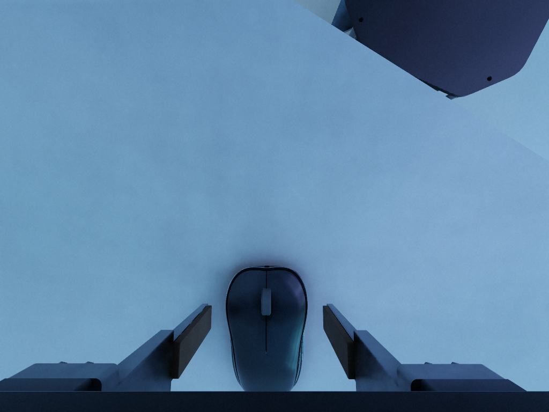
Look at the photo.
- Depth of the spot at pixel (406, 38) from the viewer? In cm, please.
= 53.1
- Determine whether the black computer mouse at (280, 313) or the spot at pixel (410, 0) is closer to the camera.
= black computer mouse at (280, 313)
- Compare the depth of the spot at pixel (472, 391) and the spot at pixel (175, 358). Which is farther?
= spot at pixel (175, 358)
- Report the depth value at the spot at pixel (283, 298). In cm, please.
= 13.5
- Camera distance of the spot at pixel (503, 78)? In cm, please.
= 54.3
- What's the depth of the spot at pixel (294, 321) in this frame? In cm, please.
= 13.4
